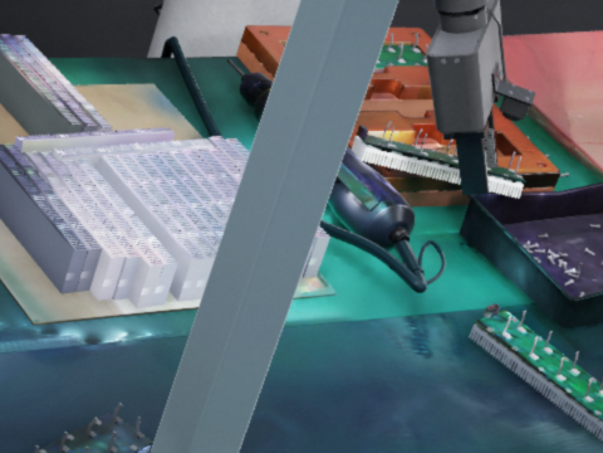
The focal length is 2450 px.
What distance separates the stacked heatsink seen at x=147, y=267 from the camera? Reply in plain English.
From the viewpoint of this photo, the stacked heatsink seen at x=147, y=267 is 7 feet away.
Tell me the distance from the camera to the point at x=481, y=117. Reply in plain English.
The camera sees the point at x=481, y=117 at a depth of 7 feet.
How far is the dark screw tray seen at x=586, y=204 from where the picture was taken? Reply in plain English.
Seen from the camera, the dark screw tray seen at x=586, y=204 lies at a depth of 8 feet.
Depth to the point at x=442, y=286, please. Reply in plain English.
The point at x=442, y=286 sits 7 feet from the camera.
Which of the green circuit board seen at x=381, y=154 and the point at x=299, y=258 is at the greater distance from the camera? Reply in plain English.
When the green circuit board seen at x=381, y=154 and the point at x=299, y=258 are compared by camera distance, the farther is the green circuit board seen at x=381, y=154.
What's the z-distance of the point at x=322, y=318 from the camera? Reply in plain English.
The z-distance from the camera to the point at x=322, y=318 is 7 feet.
